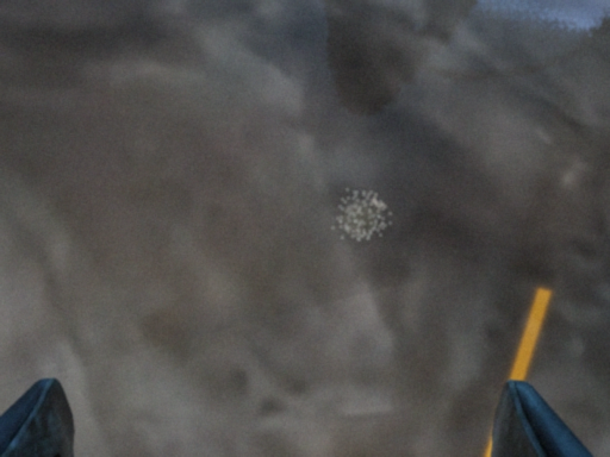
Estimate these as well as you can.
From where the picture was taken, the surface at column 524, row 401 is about 106 millimetres away.
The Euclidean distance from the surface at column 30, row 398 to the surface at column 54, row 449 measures 9 millimetres.
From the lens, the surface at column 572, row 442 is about 97 millimetres away.
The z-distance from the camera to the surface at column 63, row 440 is 112 millimetres.
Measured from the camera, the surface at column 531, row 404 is 106 millimetres away.
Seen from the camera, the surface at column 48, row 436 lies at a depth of 105 millimetres.
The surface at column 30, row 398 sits 107 millimetres from the camera.
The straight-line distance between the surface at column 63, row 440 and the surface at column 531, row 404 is 77 millimetres.
